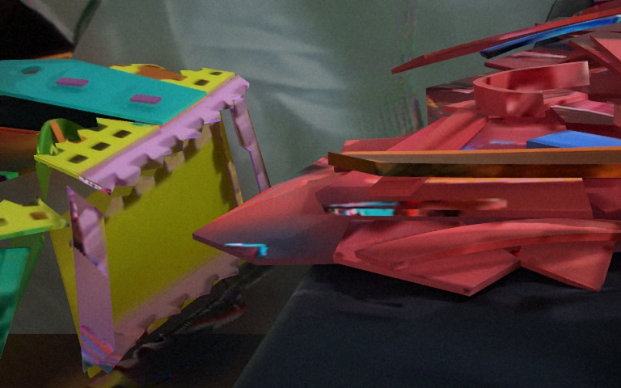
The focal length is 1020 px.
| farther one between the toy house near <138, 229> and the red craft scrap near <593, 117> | the toy house |
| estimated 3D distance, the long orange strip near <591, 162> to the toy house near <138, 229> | 0.518 metres |
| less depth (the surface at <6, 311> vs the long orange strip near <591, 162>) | the long orange strip near <591, 162> |
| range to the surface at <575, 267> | 0.272 metres |
